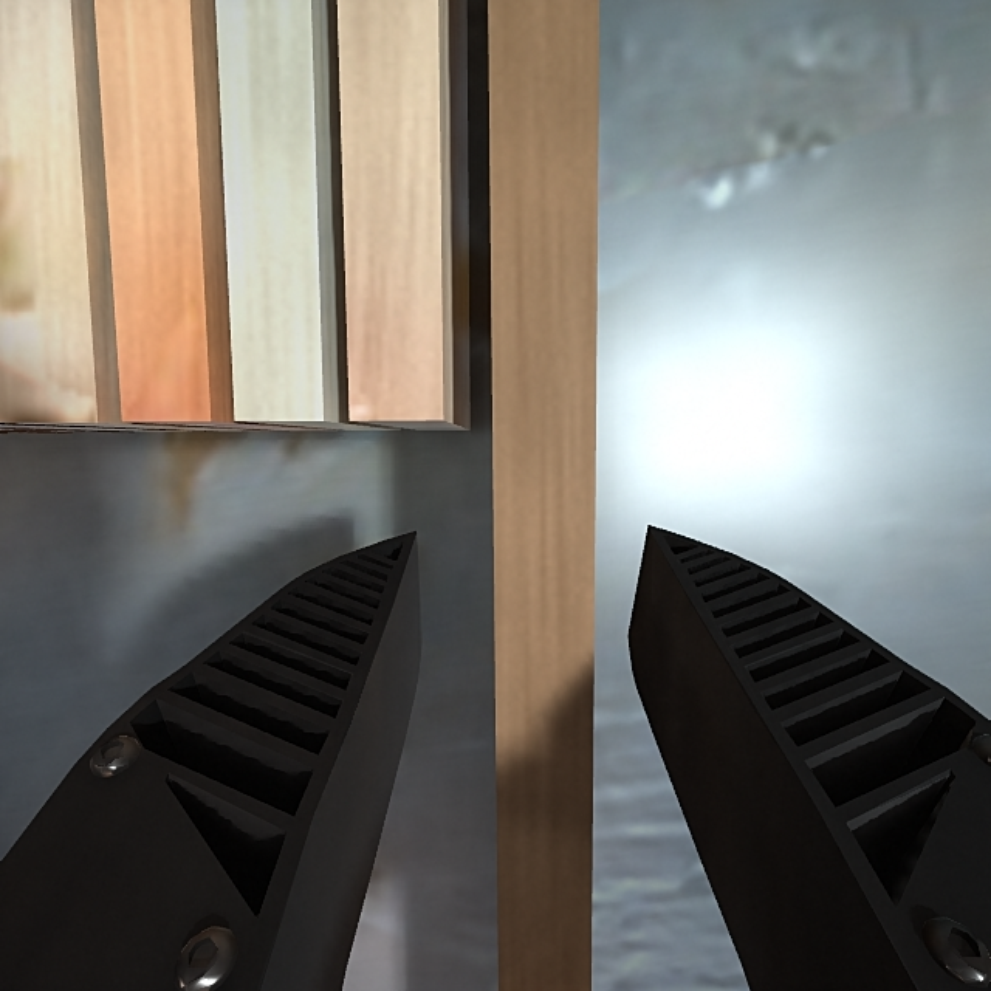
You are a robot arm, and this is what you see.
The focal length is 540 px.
[request] Report fingertip-to-spot at pixel (x=82, y=113) range. [inches]
[reply] 3.6 inches
[request] Project the fingertip-to-spot at pixel (x=745, y=324) vector onto the approach axis: how long is it in inches?
[reply] 2.5 inches
[request] How far must the arm move sideways so the gripper is aligned with the spot at pixel (x=745, y=324) in inches?
[reply] Right: 2.2 inches
[request] Please find the distance between the spot at pixel (x=744, y=510) and the gripper's fingertips. [inches]
[reply] 2.9 inches
